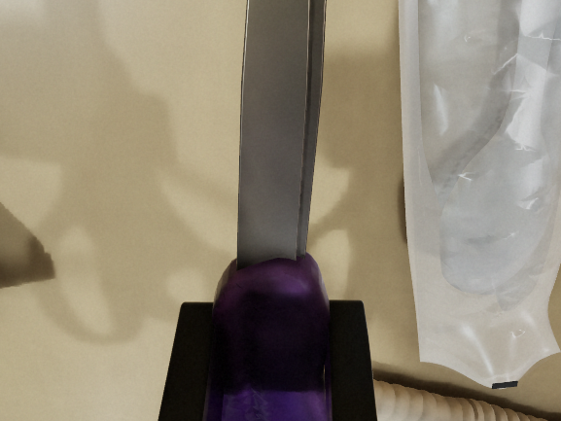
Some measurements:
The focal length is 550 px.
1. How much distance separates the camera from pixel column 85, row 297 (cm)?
The depth is 20.2 cm.
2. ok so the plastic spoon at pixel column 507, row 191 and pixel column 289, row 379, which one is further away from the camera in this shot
I think the plastic spoon at pixel column 507, row 191.
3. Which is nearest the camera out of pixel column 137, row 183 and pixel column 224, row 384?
Pixel column 224, row 384, by the look of it.
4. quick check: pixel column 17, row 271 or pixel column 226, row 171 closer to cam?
pixel column 226, row 171
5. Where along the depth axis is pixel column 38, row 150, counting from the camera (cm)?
16.2 cm from the camera.
